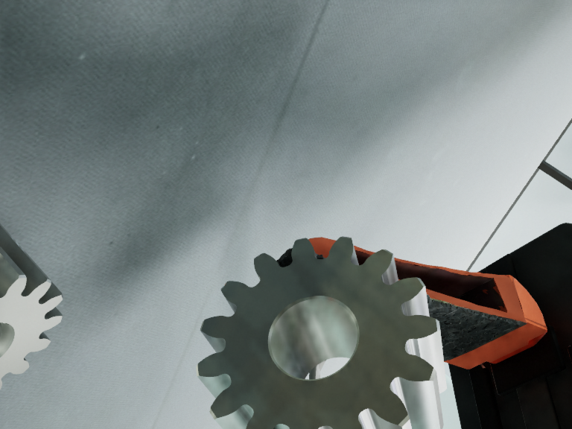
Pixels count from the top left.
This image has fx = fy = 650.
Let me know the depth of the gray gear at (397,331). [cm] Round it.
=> The camera is 11 cm from the gray gear at (397,331).
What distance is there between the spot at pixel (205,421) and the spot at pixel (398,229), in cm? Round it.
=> About 19 cm apart.
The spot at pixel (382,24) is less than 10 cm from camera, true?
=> Nope
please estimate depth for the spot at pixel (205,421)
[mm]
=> It's 424 mm away.
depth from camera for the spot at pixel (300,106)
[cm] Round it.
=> I'd say 26 cm.
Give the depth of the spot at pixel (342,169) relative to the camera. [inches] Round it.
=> That's 13 in.
